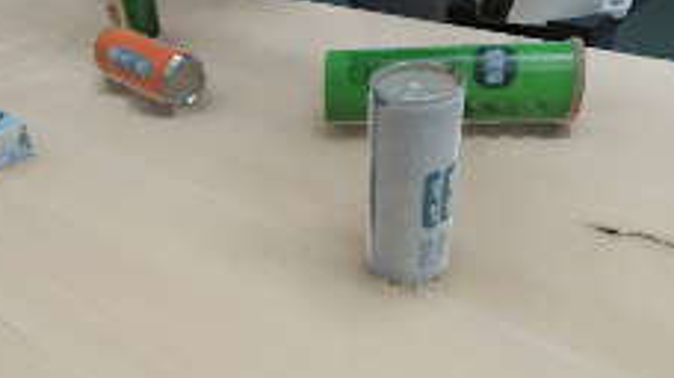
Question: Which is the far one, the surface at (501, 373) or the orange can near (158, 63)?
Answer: orange can near (158, 63)

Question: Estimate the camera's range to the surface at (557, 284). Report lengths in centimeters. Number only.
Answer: 43.7

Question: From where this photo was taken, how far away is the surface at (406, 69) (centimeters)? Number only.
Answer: 40.8

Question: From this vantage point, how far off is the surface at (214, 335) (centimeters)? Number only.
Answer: 39.8

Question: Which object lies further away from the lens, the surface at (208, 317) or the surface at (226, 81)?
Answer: surface at (226, 81)

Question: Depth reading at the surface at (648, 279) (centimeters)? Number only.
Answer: 44.1

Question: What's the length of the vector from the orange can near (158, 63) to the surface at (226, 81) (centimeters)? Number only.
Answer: 9.9

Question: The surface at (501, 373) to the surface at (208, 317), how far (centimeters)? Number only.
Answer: 17.7

